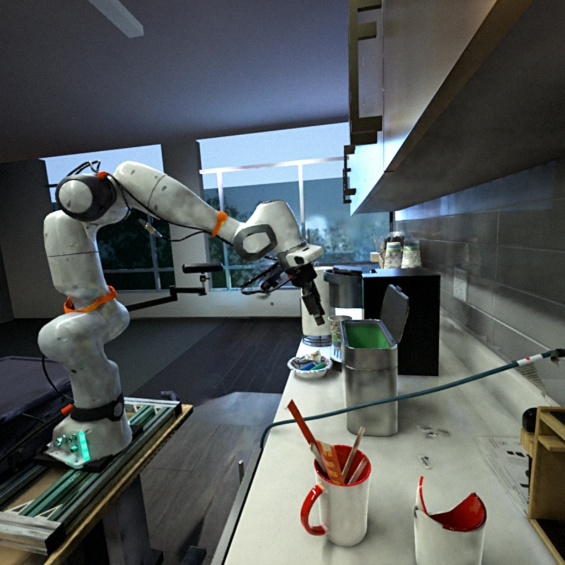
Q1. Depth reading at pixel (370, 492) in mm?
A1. 579

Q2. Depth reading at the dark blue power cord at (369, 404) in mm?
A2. 667

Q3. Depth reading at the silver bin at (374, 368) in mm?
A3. 707

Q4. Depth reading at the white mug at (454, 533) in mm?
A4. 387

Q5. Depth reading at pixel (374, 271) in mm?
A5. 1183

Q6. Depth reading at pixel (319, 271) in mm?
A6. 1284

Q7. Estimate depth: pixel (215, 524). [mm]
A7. 1488

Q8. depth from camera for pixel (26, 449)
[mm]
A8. 842

